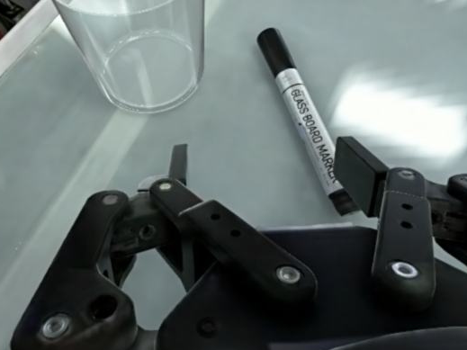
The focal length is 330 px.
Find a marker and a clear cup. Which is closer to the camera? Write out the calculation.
Marker: pixel (303, 108), depth ~ 20.6 cm
Clear cup: pixel (153, 46), depth ~ 16.5 cm
Depths: 16.5 < 20.6
Closer: clear cup
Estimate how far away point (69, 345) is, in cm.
6.4
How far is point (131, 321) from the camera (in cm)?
7.1
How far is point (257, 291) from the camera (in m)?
0.07
